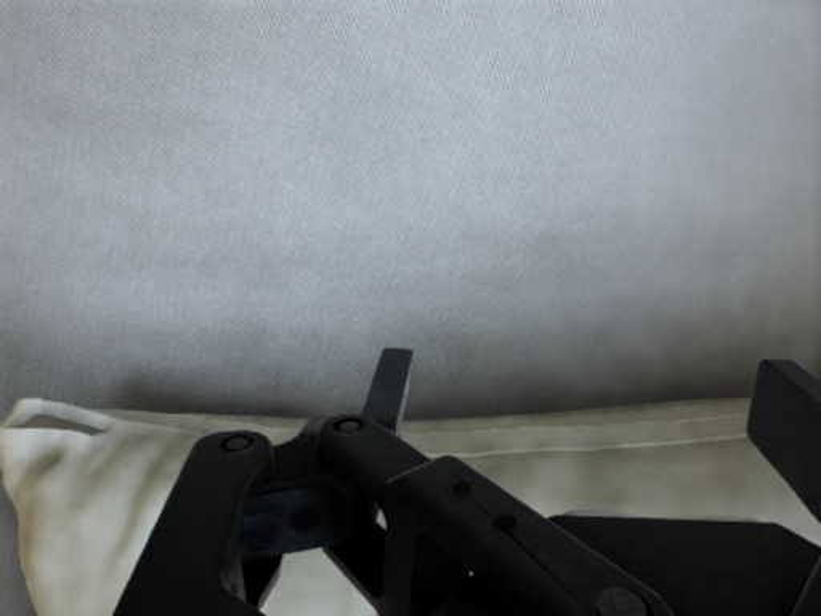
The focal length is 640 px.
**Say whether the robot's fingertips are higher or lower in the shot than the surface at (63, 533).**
Higher

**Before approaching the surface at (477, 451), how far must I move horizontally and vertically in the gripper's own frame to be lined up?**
Left by 21 millimetres; down by 56 millimetres

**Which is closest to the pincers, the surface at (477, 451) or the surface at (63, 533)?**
The surface at (477, 451)

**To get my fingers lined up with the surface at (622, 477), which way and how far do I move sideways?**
Right by 27 millimetres

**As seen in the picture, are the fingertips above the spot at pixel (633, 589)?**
Yes

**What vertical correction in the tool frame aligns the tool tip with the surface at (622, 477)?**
Down by 55 millimetres

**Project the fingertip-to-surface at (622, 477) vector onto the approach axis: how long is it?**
31 millimetres

